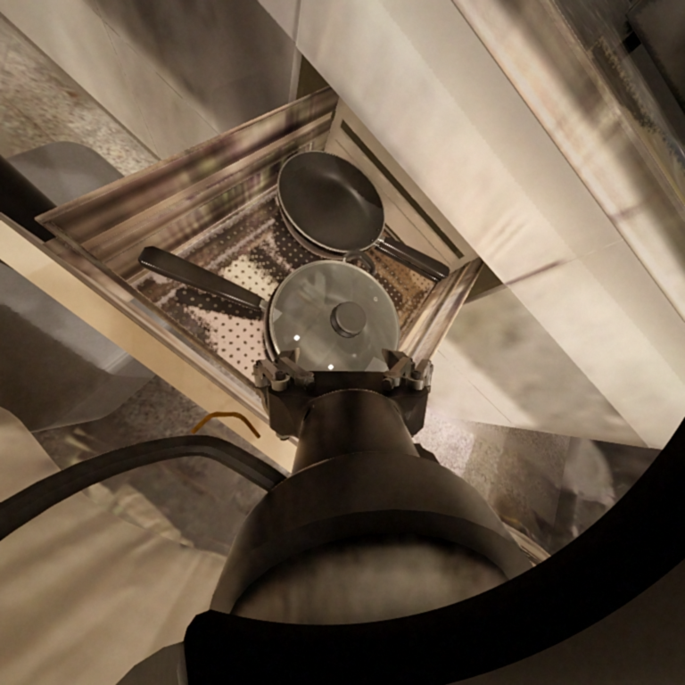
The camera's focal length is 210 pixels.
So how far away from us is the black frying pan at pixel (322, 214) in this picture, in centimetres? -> About 43.0 cm
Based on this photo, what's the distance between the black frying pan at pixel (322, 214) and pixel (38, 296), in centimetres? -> About 58.8 cm
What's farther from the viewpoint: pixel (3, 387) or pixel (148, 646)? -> Pixel (3, 387)
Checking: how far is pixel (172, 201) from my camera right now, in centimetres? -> About 28.1 cm
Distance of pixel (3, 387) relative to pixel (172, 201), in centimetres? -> About 48.5 cm
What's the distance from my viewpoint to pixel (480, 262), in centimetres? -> About 41.7 cm
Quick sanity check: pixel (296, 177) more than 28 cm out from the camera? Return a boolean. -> True
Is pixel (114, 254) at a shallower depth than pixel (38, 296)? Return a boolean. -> True
